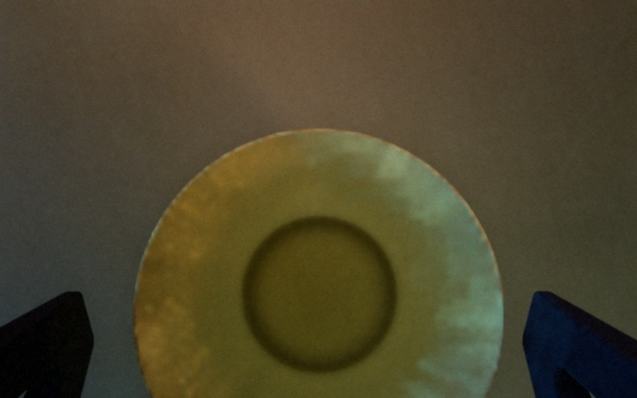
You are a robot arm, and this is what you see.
point (129, 322) relative offset (hand frame) ... 6.3 centimeters left, 5.7 centimeters down and 5.9 centimeters forward
axial distance tip to point (262, 80) ... 11.2 centimeters
fingertips to point (274, 235) along approach axis ... 7.4 centimeters
point (274, 235) left/right of gripper ... left
pre-approach end effector alignment for point (262, 80) ... 1.7 centimeters left and 1.2 centimeters up
